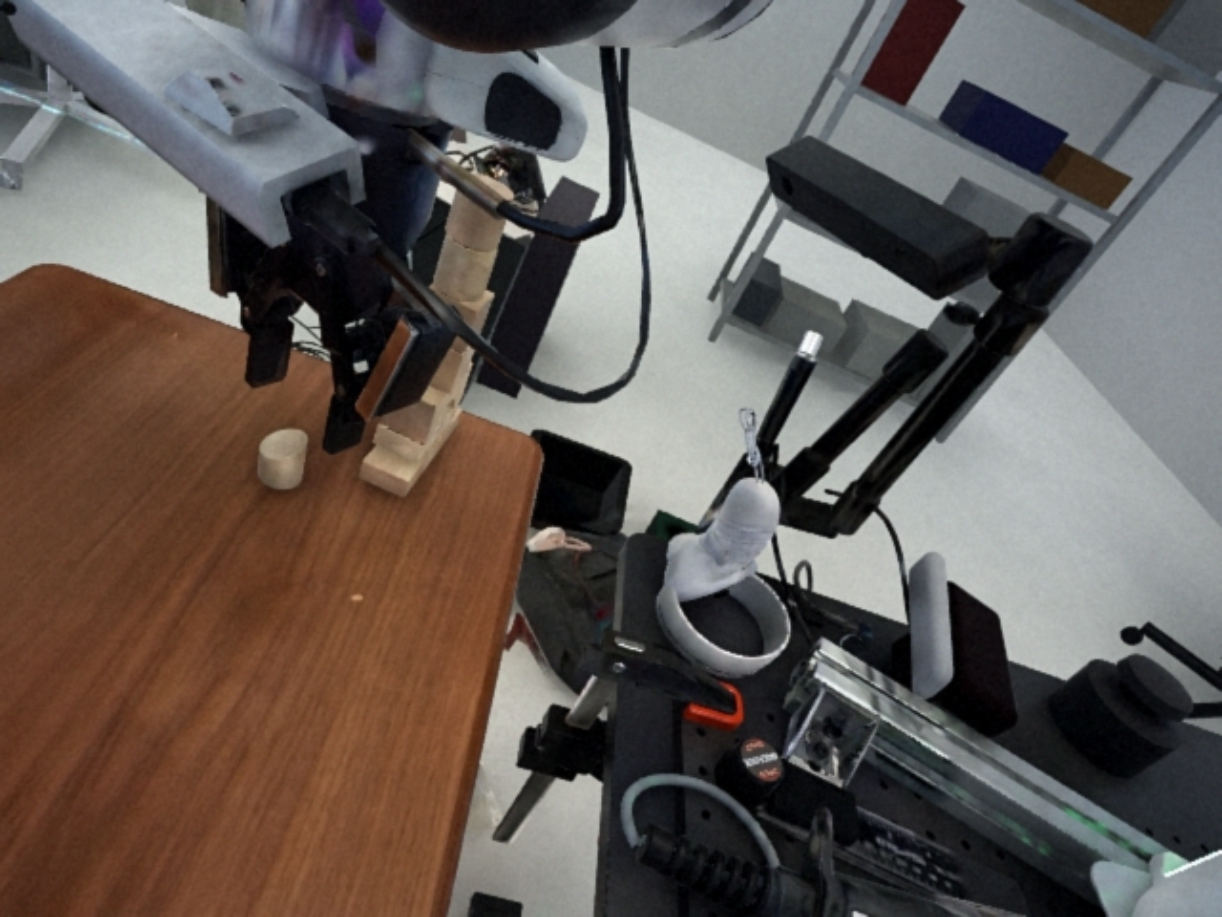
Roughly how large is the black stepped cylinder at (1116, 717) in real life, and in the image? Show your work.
Real size ≈ 9.4 cm
Endpoints: (1077, 750), (1171, 674)
Size in the image = √((1171 − 1077)² + (750 − 674)²) = 121 px
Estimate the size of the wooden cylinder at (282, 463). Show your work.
Real size ≈ 3.2 cm
Endpoints: (282, 430), (282, 488)
Size in the image = 488 − 430 = 58 px
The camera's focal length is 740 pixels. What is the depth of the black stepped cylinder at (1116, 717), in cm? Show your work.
Depth = focal length × real size ÷ size in the image = 740 × 9.4 ÷ 121 = 57.5 cm
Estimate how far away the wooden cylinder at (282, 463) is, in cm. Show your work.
Depth = focal length × real size ÷ size in the image = 740 × 3.2 ÷ 58 = 40.8 cm
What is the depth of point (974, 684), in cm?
45.9
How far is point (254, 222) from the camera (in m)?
0.21
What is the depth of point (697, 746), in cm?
43.0
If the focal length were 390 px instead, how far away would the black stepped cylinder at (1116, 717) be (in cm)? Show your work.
Depth = focal length × real size ÷ size in the image = 390 × 9.4 ÷ 121 = 30.3 cm
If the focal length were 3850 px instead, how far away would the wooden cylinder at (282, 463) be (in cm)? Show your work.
Depth = focal length × real size ÷ size in the image = 3850 × 3.2 ÷ 58 = 212.4 cm
